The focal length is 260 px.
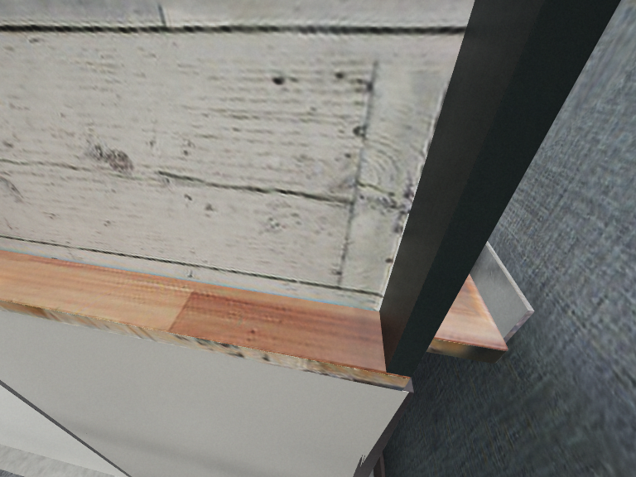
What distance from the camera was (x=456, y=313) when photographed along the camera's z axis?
0.505ft

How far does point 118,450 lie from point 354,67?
0.490m

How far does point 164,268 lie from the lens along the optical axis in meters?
0.145

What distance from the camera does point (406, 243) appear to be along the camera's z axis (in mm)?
111

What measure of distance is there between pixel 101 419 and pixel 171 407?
13.3cm

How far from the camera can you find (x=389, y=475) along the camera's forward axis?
47.0cm

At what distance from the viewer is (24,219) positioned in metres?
0.132

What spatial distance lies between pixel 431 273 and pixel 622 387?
154 millimetres

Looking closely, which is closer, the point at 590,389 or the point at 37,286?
the point at 37,286

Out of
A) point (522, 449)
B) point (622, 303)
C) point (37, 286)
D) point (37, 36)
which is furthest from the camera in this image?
point (522, 449)

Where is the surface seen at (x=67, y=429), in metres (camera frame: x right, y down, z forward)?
(-0.322, 0.243, 0.287)

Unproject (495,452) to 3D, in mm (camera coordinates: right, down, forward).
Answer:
(140, 176, 236)

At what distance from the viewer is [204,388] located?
0.515ft

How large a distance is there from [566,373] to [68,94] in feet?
1.000

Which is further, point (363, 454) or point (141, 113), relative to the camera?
point (363, 454)

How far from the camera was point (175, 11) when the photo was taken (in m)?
0.076

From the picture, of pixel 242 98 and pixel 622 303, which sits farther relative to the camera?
pixel 622 303

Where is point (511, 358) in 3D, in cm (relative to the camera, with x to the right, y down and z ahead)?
(14.9, 9.7, 23.3)

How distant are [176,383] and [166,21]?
18.9 cm

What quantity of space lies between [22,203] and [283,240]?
0.500ft

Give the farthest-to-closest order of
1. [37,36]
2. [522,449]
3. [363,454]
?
1. [522,449]
2. [363,454]
3. [37,36]

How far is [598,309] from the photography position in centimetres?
17.4

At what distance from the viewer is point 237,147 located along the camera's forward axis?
0.100 m
